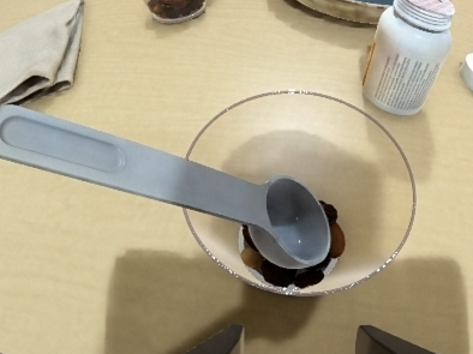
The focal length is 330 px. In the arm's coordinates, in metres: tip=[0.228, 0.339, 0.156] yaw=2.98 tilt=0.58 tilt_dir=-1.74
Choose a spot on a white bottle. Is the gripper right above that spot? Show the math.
White bottle: at (388, 84)
Going straight down, the gripper lands at: (288, 349)
Offset right in the image ≈ 0.067 m
Offset up in the image ≈ 0.161 m
Image right, in the arm's axes = (cos(yaw), sin(yaw)) = (cos(2.98), sin(2.98)) = (-0.987, 0.161)
Image up, in the arm's axes = (-sin(yaw), cos(yaw)) = (-0.161, -0.987)
Move = offset right × image right + offset up × image up = 0.067 × (-0.987, 0.161) + 0.161 × (-0.161, -0.987) = (-0.092, -0.148) m
Target = tip + move = (0.228, 0.339) + (-0.092, -0.148) = (0.136, 0.191) m
Distance to move = √((-0.092)² + (-0.148)²) = 0.174 m
Lined up (within 0.02 m)? 0.174 ≥ 0.02, so no
